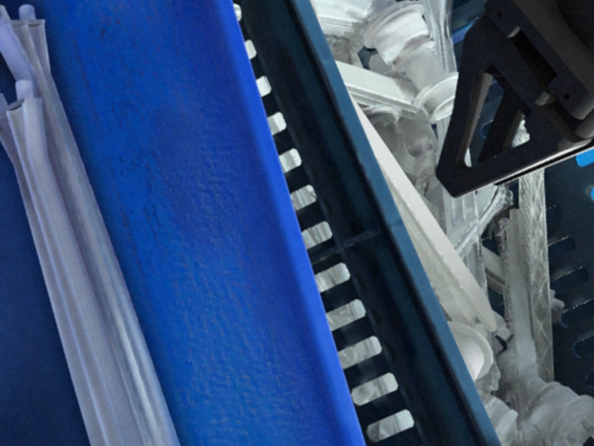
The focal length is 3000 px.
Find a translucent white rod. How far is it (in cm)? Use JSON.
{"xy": [99, 387], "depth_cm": 116.2}
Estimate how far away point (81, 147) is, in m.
1.21
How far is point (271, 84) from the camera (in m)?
1.42
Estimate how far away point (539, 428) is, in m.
1.66
